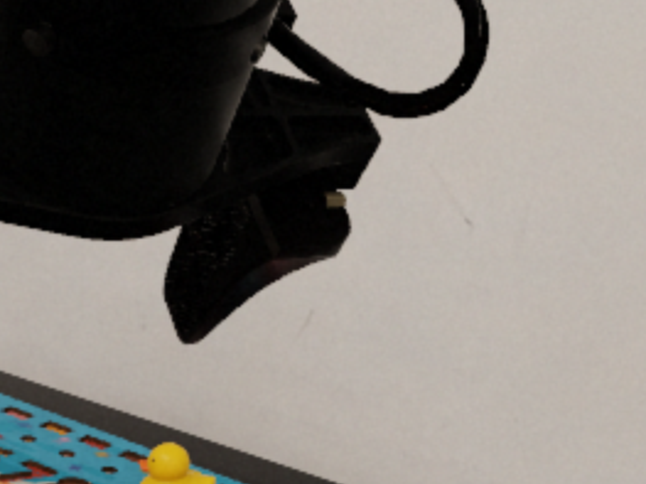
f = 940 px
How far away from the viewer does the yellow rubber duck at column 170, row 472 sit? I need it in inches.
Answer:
23.7 in.
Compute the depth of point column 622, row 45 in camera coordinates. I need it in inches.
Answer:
25.1 in.
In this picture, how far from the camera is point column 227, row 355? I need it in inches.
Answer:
30.4 in.
